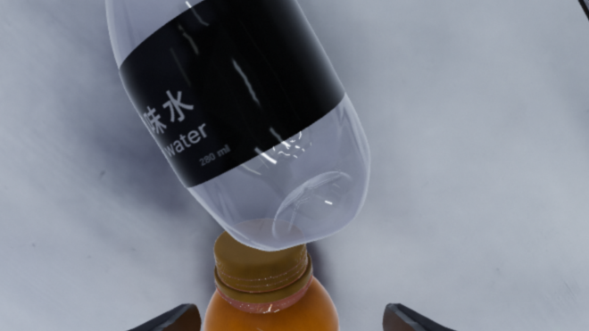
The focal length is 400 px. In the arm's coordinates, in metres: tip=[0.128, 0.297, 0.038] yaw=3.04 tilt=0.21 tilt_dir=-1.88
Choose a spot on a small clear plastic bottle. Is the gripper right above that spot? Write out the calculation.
Small clear plastic bottle: pixel (198, 97)
Spot straight below the gripper: (288, 283)
Gap right in the picture ≈ -0.020 m
Gap up in the picture ≈ 0.076 m
Picture right, in the arm's axes = (cos(yaw), sin(yaw)) = (cos(3.04), sin(3.04)) = (-0.995, 0.101)
Picture up, in the arm's axes = (-sin(yaw), cos(yaw)) = (-0.101, -0.995)
Move = gap right · picture right + gap up · picture up = -0.020 · (-0.995, 0.101) + 0.076 · (-0.101, -0.995) = (0.012, -0.078) m
Target = tip + move = (0.128, 0.297) + (0.012, -0.078) = (0.140, 0.219) m
Length of the move = √(0.012² + (-0.078)²) = 0.079 m
Lined up (within 0.02 m)? 0.079 ≥ 0.02, so no
